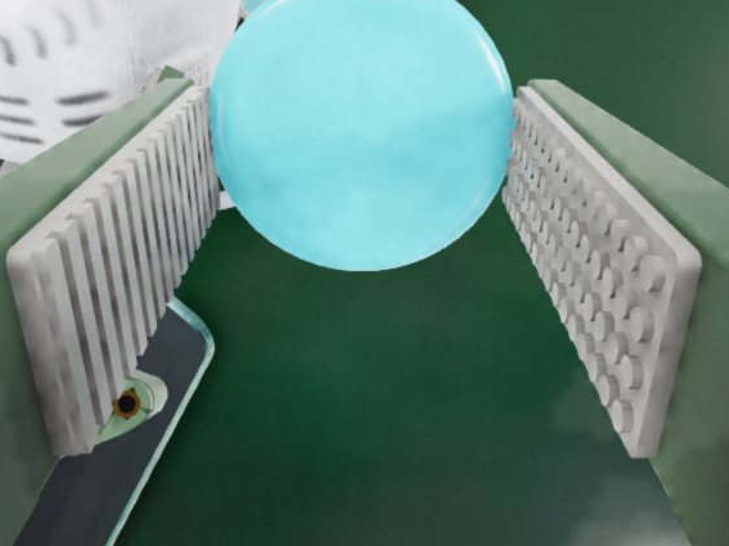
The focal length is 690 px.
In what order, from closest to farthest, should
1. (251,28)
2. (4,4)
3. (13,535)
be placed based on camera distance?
(13,535)
(251,28)
(4,4)

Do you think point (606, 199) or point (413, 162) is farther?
point (413, 162)

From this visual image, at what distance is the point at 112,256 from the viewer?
0.072m

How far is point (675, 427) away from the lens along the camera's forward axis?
0.200 feet

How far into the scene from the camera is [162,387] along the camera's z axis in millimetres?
178

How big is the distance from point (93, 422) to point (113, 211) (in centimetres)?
2.2

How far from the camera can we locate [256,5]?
0.261 metres

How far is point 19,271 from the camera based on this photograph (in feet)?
0.185

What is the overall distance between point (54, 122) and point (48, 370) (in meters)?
0.136

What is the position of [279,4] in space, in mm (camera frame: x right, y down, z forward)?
(-13, -42, 107)

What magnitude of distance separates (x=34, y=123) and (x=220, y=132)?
3.48 inches

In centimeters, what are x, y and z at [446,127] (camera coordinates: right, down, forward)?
(1.4, -2.4, 11.4)

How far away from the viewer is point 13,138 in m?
0.183

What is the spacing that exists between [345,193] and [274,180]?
13mm

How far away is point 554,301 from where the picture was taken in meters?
0.089

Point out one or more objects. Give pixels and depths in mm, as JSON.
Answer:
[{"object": "light blue cap", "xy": [365, 149], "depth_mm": 115}]

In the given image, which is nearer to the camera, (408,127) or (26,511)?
(26,511)

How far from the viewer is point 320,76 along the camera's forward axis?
11.0 centimetres
